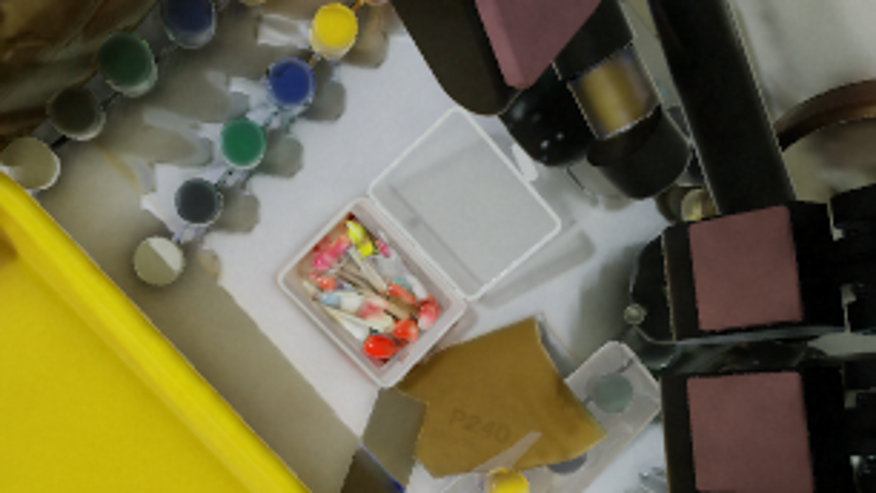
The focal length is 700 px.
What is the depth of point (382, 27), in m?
0.300
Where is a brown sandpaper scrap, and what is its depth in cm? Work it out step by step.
Pixel: (522, 391)
Edge pixels: (421, 434), (566, 382)
Size in pixels = √((566 − 421)² + (434 − 382)²) = 154 px
True size ≈ 6.9 cm
Depth = focal length × true size / size in pixels = 700 × 6.9 / 154 = 31.4 cm
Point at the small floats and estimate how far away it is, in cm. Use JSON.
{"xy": [362, 273], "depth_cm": 30.4}
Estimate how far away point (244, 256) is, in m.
0.299
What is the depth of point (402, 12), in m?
0.109
